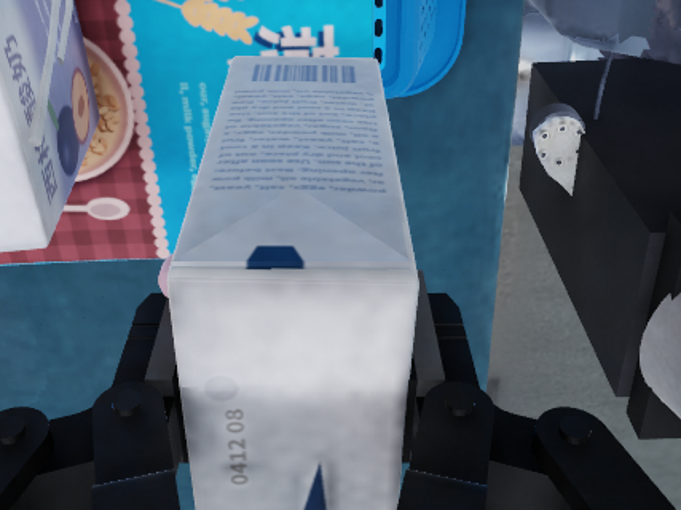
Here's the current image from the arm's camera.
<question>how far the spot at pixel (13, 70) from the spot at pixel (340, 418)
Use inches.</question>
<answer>4.8</answer>
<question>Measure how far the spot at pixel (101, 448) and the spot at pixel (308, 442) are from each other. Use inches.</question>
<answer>1.6</answer>
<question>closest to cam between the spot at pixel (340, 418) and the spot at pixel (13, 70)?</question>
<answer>spot at pixel (340, 418)</answer>
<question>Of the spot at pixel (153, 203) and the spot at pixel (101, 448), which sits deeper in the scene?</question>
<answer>spot at pixel (153, 203)</answer>
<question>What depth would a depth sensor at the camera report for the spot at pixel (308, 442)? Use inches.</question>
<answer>5.8</answer>
